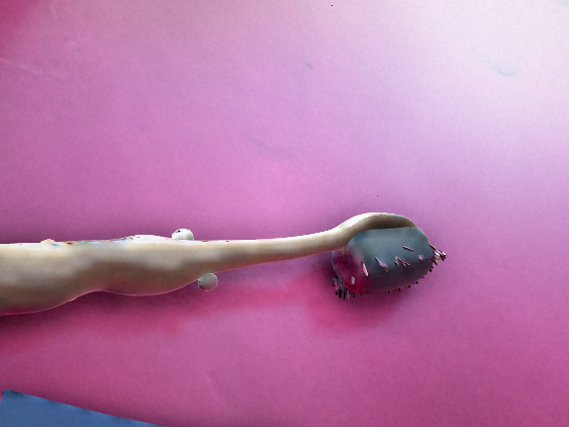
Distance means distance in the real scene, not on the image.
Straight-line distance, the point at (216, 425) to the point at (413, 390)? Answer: roughly 6.3 cm
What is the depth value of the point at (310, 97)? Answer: Roughly 54.1 cm from the viewpoint.
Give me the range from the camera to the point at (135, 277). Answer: 44.7 cm, roughly.
